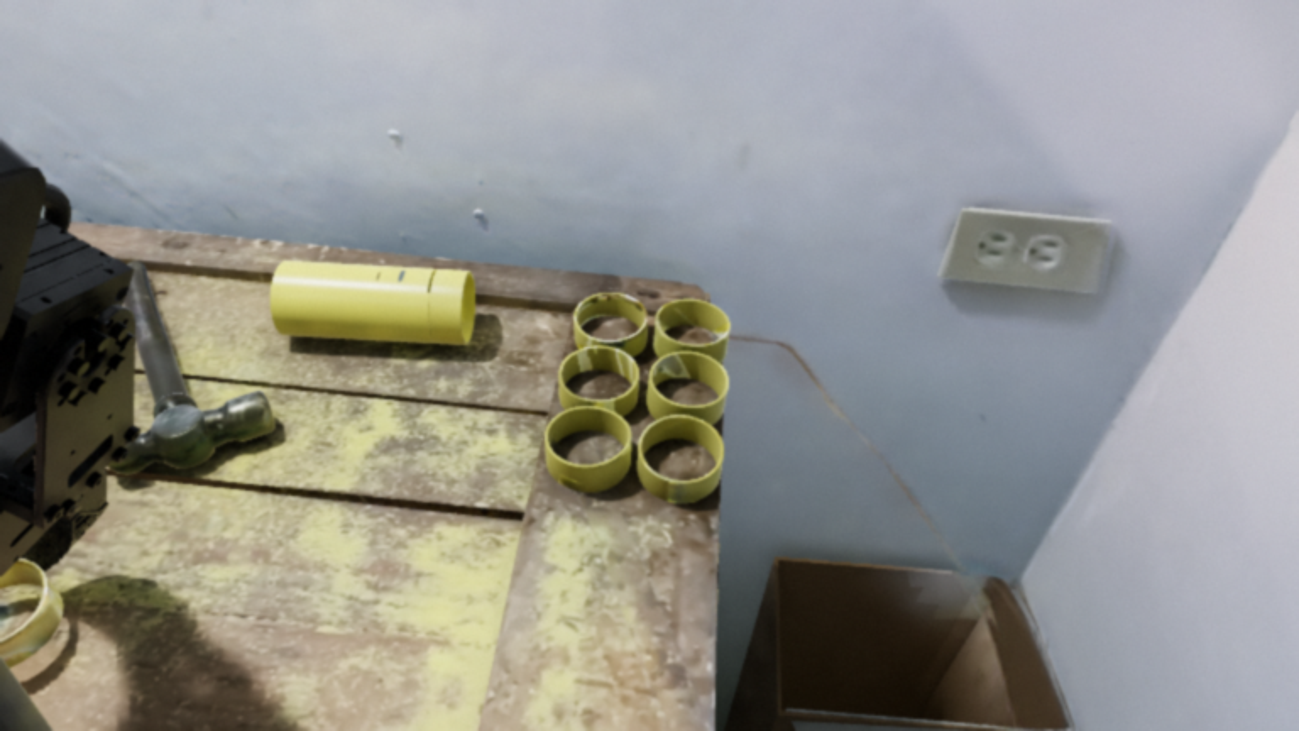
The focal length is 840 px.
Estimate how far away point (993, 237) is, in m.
0.676
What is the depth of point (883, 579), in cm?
95.7
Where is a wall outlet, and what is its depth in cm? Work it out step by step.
Position in the image: (1015, 249)
Opposite edges: (949, 242), (1105, 256)
Size in pixels = √((1105 - 949)² + (256 - 242)²) = 157 px
Real size ≈ 12.8 cm
Distance = focal length × real size / size in pixels = 840 × 12.8 / 157 = 68.5 cm
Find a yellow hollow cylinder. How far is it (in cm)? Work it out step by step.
Position in the image: (447, 322)
Opposite edges: (452, 270), (452, 344)
Size in pixels = 344 - 270 = 74 px
Real size ≈ 5.0 cm
Distance = focal length × real size / size in pixels = 840 × 5.0 / 74 = 56.8 cm
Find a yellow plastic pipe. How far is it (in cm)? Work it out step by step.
Position in the image: (383, 315)
Opposite edges: (270, 297), (429, 305)
Size in pixels = √((429 - 270)² + (305 - 297)²) = 159 px
Real size ≈ 10.4 cm
Distance = focal length × real size / size in pixels = 840 × 10.4 / 159 = 54.9 cm
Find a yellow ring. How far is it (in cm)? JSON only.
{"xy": [26, 640], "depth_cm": 39.3}
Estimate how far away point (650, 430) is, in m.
0.507
